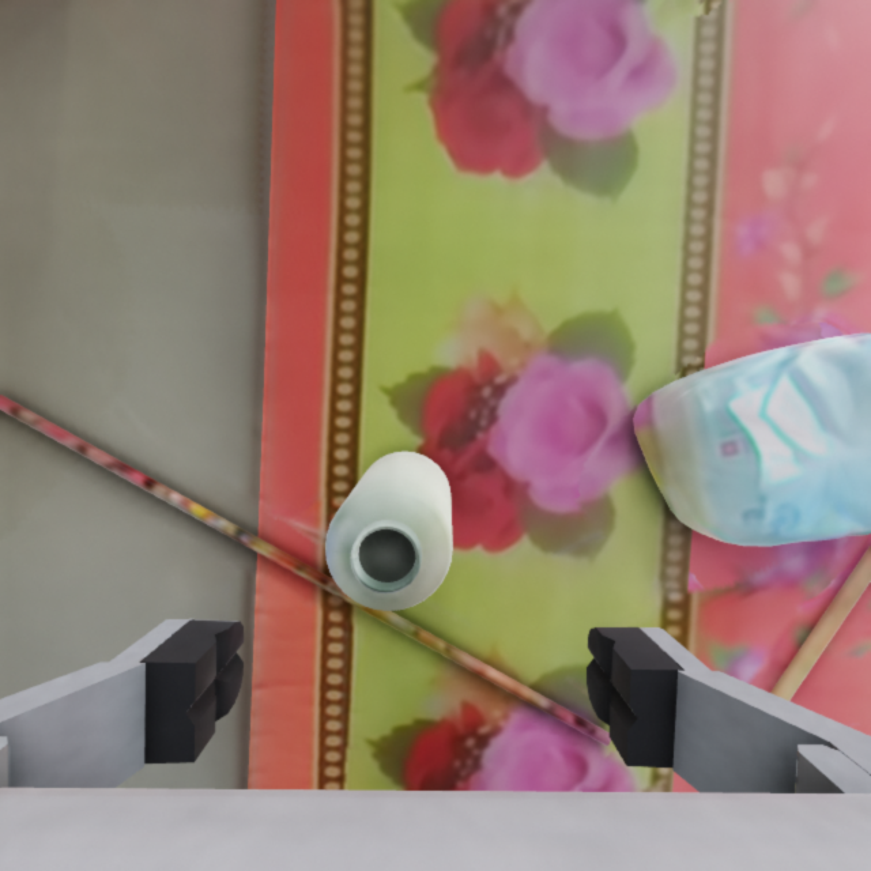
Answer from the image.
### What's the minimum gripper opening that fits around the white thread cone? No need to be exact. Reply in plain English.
It's about 5 centimetres across.

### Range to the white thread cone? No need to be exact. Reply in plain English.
14 centimetres, roughly.

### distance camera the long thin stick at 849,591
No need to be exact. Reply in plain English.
Roughly 25 centimetres from the viewpoint.

